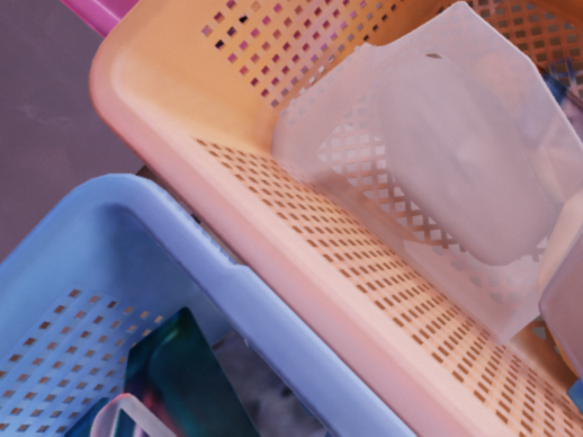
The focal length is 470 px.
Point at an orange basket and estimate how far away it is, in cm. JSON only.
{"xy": [388, 345], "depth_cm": 15.4}
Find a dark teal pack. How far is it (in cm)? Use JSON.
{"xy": [181, 368], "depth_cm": 24.1}
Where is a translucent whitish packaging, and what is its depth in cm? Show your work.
Location: (447, 98)
Edge pixels: (384, 244), (533, 62)
Span in pixels = √((533 − 384)² + (244 − 62)²) = 235 px
True span ≈ 13.9 cm
Distance = focal length × true span ÷ span in pixels = 470 × 13.9 ÷ 235 = 27.8 cm
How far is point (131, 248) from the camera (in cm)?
21.9
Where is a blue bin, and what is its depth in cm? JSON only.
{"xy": [141, 253], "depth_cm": 22.3}
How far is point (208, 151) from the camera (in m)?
0.216
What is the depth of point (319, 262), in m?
0.178
